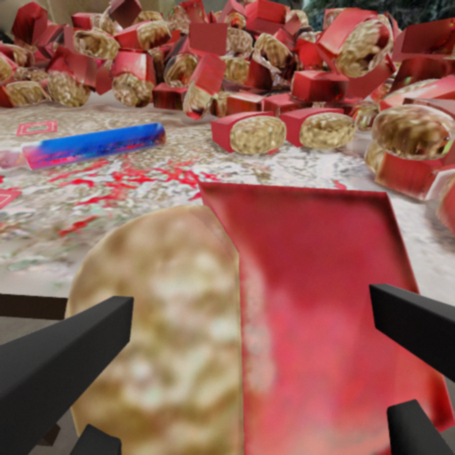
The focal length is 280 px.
how much distance between gripper fingers and the blue cylinder
Measure in cm. No need to be exact. Tell me briefly. 29 cm from the fingertips.
